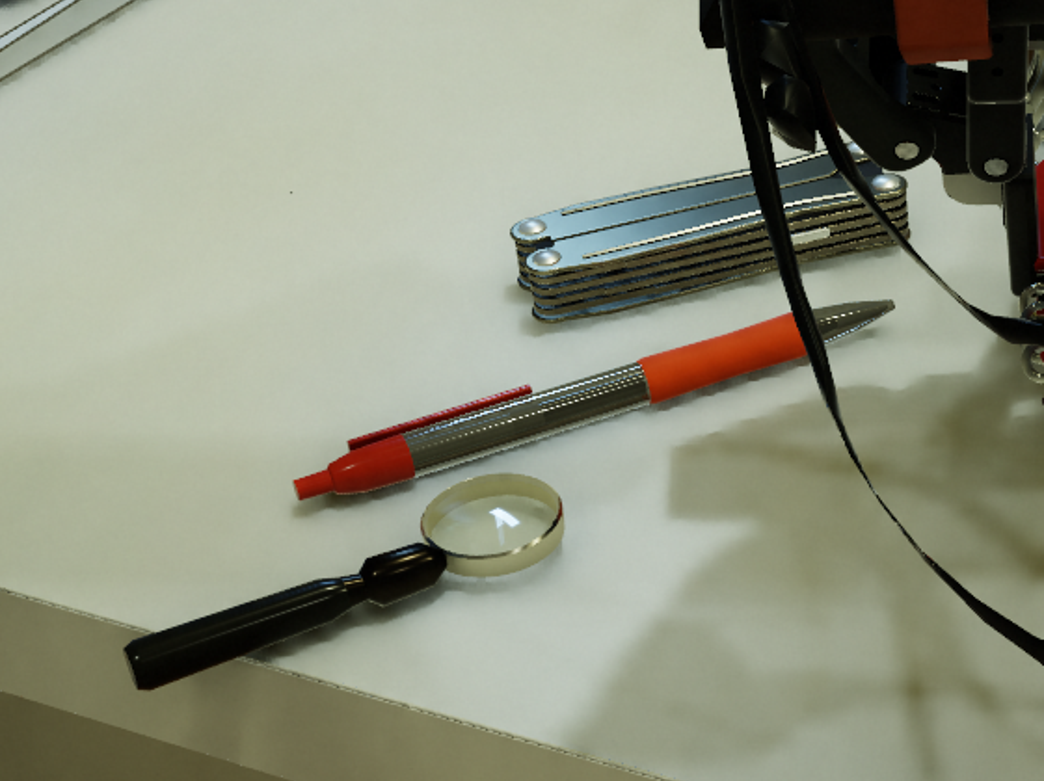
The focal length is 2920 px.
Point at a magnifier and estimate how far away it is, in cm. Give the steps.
Location: (492, 514)
Endpoints: (128, 643), (561, 502)
Apparent span = √((561 - 128)² + (643 - 502)²) = 455 px
Real span ≈ 9.8 cm
Depth = focal length · real span / apparent span = 2920 · 9.8 / 455 = 62.9 cm
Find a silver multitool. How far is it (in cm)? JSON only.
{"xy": [639, 251], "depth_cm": 69.3}
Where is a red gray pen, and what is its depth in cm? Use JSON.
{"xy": [776, 344], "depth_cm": 66.7}
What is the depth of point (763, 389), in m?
0.666
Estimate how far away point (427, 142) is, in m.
0.786
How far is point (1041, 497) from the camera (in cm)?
61.7
